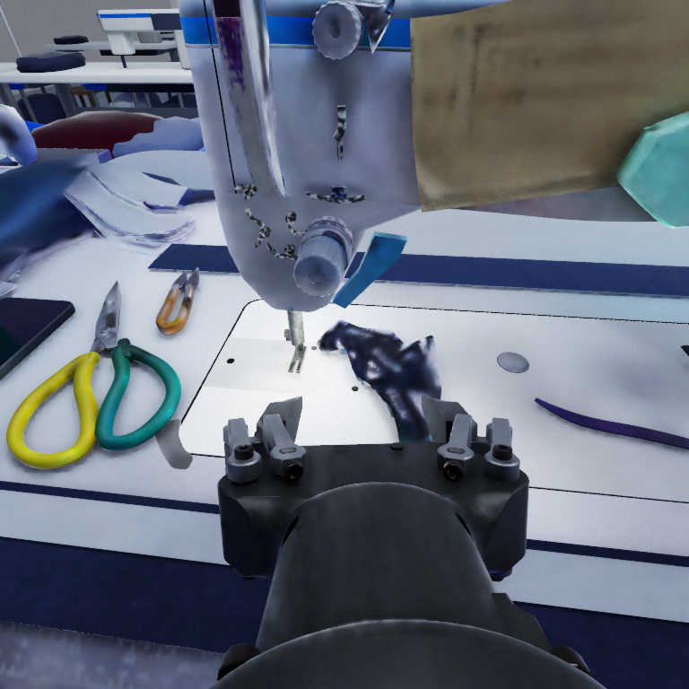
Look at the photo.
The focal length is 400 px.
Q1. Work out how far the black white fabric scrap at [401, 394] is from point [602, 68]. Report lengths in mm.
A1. approximately 189 mm

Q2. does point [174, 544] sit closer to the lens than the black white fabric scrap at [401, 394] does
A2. yes

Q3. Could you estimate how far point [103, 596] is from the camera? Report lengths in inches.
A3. approximately 7.3 in

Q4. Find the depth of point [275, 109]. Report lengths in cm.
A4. approximately 16.8 cm

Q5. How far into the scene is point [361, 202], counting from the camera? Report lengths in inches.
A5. approximately 7.3 in

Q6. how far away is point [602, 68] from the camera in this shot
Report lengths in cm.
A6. approximately 13.9 cm

